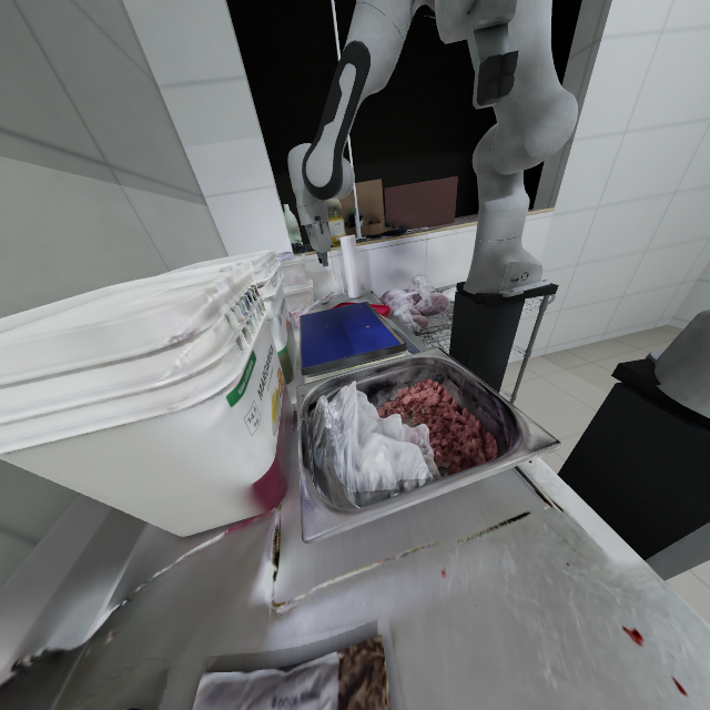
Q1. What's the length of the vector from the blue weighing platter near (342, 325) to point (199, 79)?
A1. 110.6 centimeters

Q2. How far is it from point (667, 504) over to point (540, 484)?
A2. 14.6 centimeters

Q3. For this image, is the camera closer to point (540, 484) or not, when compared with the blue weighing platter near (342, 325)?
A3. yes

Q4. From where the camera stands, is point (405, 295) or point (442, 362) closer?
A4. point (442, 362)

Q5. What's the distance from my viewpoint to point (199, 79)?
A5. 80.0 centimeters

